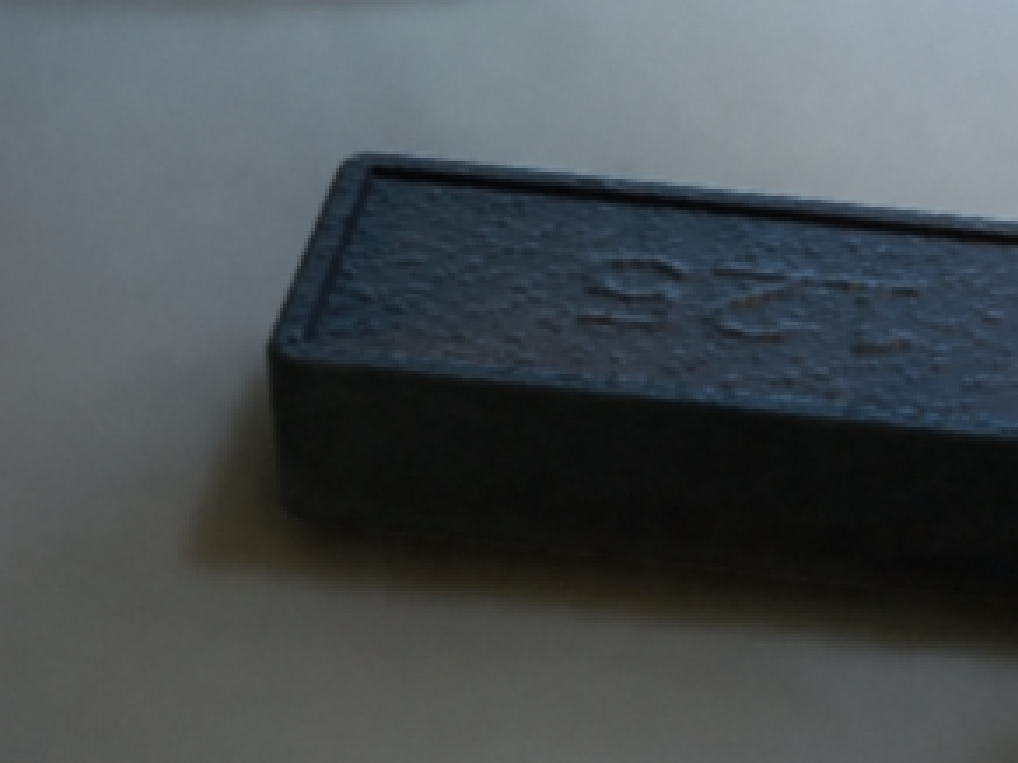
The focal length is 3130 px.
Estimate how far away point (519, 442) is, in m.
0.42
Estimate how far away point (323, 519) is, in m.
0.43
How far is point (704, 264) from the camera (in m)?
0.44
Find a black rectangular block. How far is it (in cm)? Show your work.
Pixel: (456, 320)
Endpoints: (713, 570), (755, 192)
Size in pixels = √((755 - 713)² + (570 - 192)²) = 380 px
Physical size ≈ 5.6 cm
Depth = focal length · physical size / size in pixels = 3130 · 5.6 / 380 = 46.1 cm
